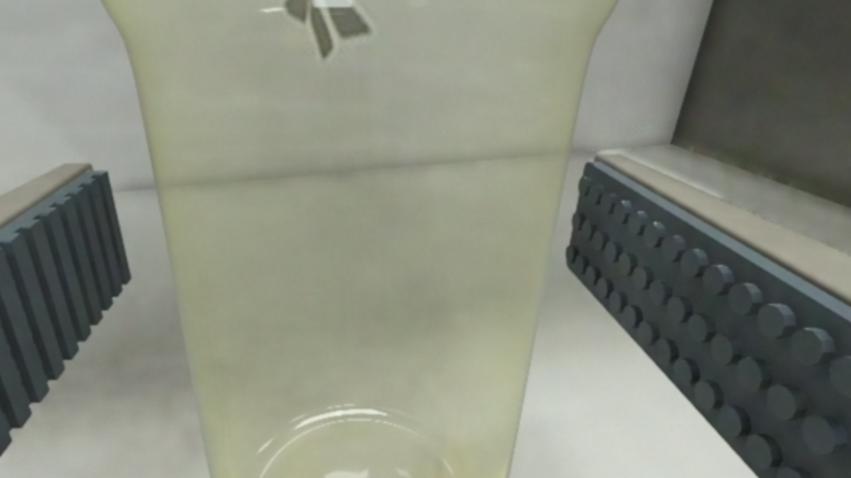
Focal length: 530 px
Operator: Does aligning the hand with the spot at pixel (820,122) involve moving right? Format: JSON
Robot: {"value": true}
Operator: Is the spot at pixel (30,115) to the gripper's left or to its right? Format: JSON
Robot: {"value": "left"}
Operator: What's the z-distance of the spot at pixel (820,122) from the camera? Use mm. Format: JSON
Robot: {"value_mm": 270}
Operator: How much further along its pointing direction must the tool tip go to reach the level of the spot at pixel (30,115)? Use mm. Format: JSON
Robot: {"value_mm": 175}
